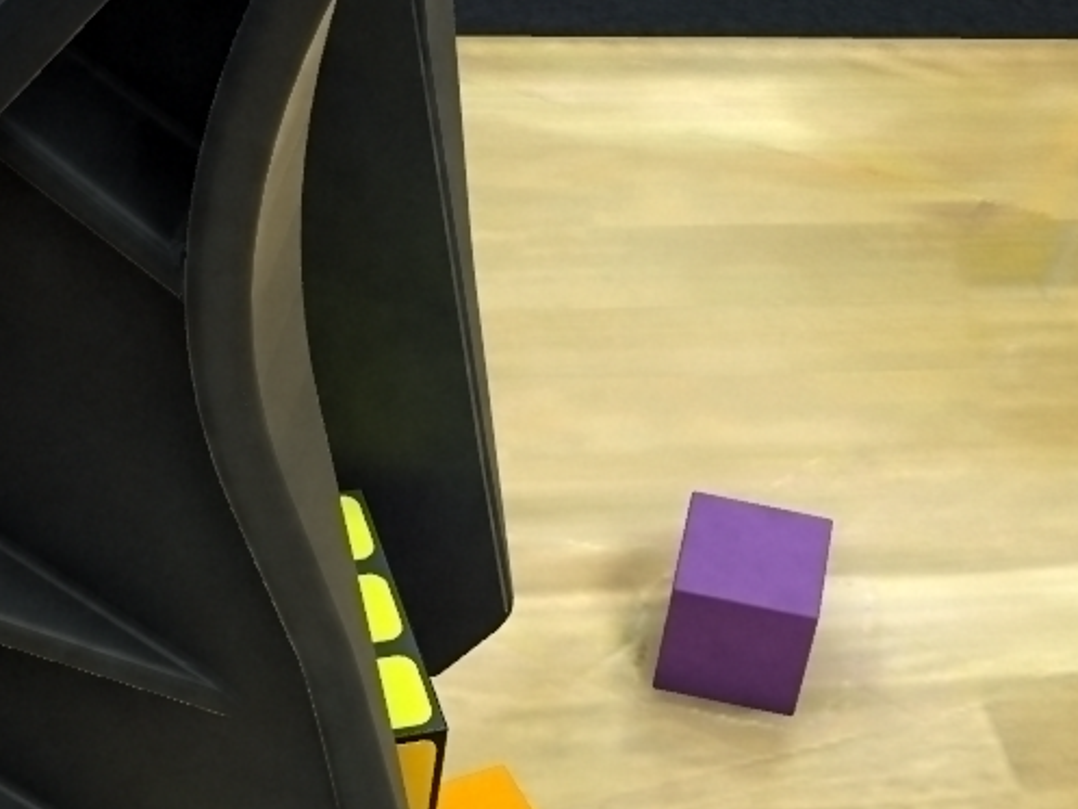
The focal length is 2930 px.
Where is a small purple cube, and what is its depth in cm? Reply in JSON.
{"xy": [768, 630], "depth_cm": 50.4}
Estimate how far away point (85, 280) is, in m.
0.195
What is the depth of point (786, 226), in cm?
62.2
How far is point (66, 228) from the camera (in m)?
0.192
